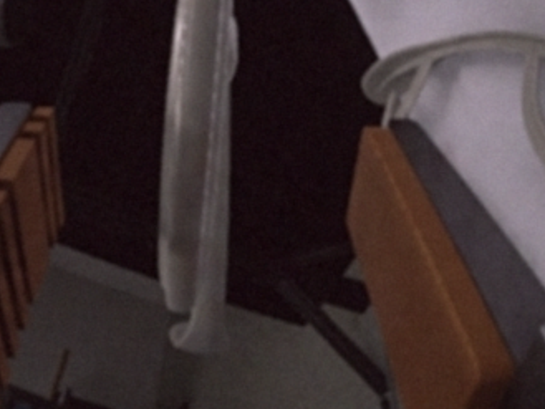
Let me know the depth of the spot at 370,47. Report lengths in feet. Number only.
Answer:
4.9
camera distance: the spot at 431,340 less than the spot at 96,211? Write 1 for yes and 0 for no.
Answer:
1
Is the spot at 63,20 set back farther from the camera than the spot at 504,279? Write 1 for yes and 0 for no.
Answer:
1
How far away does the spot at 297,2 sit from the point where this was shot? Report lengths in feet. Number only.
Answer:
4.6
I'd like to know the distance between the spot at 63,20 and the spot at 96,211. Report lengths in feet. Number only.
Answer:
1.7
